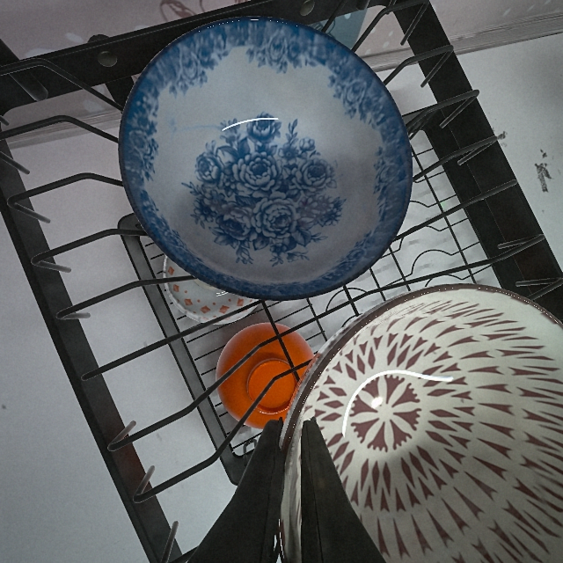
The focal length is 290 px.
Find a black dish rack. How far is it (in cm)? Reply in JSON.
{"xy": [464, 124], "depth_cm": 14.5}
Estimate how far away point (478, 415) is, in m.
0.126
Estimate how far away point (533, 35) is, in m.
0.490
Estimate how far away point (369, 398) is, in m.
0.128
